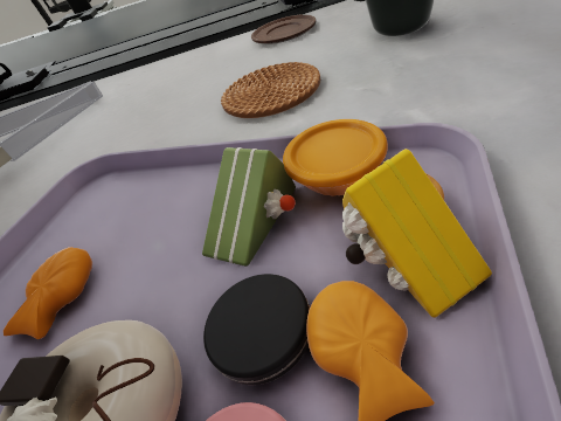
Input: The green striped pastry located at (258, 187) vs the black cookie located at (249, 340): is the first one farther from the camera?
[A] Yes
[B] No
Output: A
Input: The orange round disc located at (353, 149) vs the spot at (347, 214): is the first one farther from the camera?
[A] No
[B] Yes
Output: B
Input: The small orange pastry located at (56, 287) vs the spot at (470, 347): is the first one farther from the camera?
[A] No
[B] Yes
Output: B
Input: The spot at (240, 14) vs the spot at (533, 26): is the first one farther from the camera?
[A] No
[B] Yes
Output: B
Input: The spot at (396, 6) vs the spot at (288, 173): is the first one farther from the camera?
[A] No
[B] Yes
Output: B
Input: What's the depth of the spot at (527, 158) in this frame?
[A] 33.5 in
[B] 15.5 in
[C] 7.2 in
Output: C
